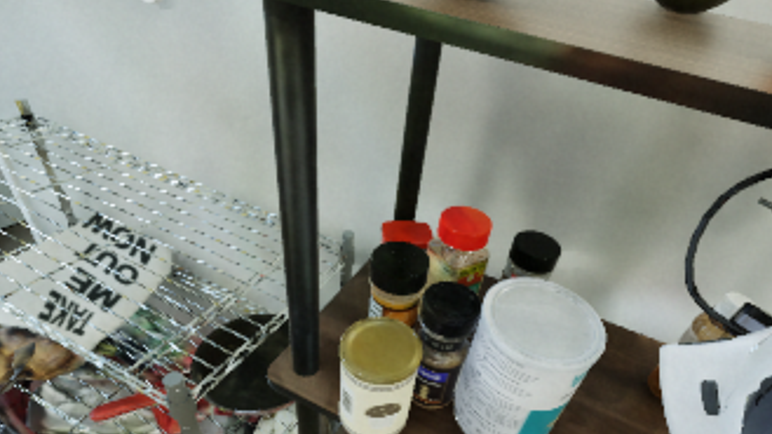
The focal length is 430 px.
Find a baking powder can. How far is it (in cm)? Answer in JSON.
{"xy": [393, 402], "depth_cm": 37.0}
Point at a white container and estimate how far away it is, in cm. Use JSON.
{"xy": [503, 407], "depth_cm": 37.1}
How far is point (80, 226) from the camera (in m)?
1.133
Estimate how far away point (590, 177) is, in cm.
60.0
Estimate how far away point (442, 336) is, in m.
0.374
